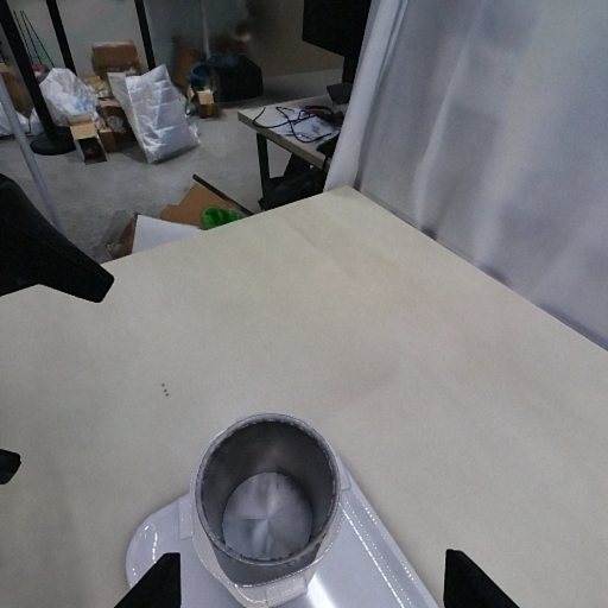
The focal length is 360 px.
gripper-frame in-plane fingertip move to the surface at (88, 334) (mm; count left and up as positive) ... [277, 22]
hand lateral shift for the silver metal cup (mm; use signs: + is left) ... 19
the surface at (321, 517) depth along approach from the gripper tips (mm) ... 72
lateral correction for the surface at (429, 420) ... right
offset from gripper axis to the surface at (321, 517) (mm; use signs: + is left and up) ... [-6, -31]
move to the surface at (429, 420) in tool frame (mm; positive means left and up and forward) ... [-136, -63, 268]
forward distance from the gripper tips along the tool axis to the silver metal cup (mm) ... 102
